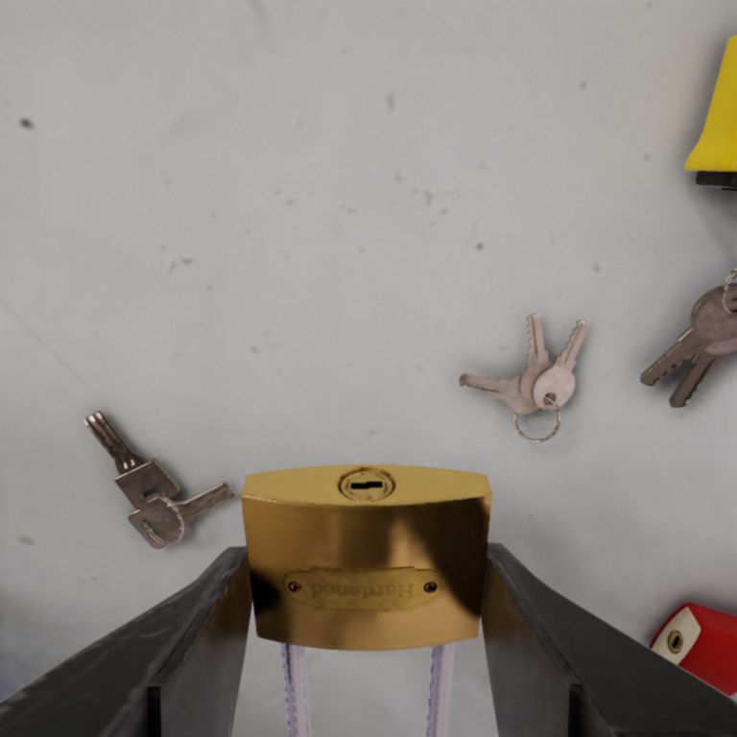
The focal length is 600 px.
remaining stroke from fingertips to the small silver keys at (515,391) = 45 millimetres
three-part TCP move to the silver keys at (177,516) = 72 millimetres left; 1 millimetre up; 68 millimetres forward
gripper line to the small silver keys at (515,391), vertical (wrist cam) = 50 millimetres up
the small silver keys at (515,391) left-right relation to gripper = right
